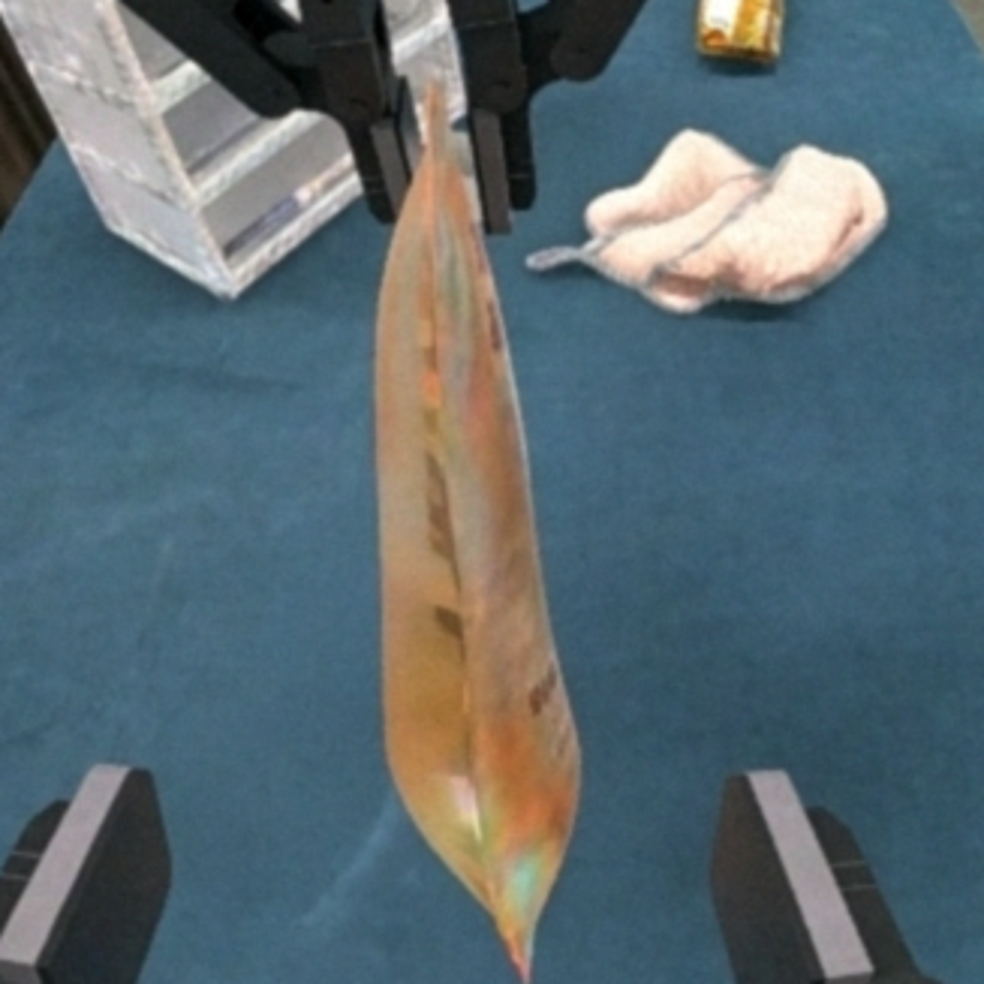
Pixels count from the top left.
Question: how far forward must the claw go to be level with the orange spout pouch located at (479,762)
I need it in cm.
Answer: 4.6 cm

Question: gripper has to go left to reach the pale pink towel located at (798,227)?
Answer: nope

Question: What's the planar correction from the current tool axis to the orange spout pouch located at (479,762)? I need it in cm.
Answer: right by 0.6 cm, then down by 2.5 cm

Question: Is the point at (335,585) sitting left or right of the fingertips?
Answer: left

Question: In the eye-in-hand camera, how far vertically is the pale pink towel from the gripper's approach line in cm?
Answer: up by 4.2 cm

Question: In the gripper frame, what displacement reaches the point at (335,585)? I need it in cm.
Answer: left by 5.4 cm, then down by 10.3 cm, then forward by 27.2 cm

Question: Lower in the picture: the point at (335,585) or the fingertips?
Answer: the fingertips

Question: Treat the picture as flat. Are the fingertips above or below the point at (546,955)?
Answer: above

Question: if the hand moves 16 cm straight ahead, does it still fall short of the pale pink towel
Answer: yep

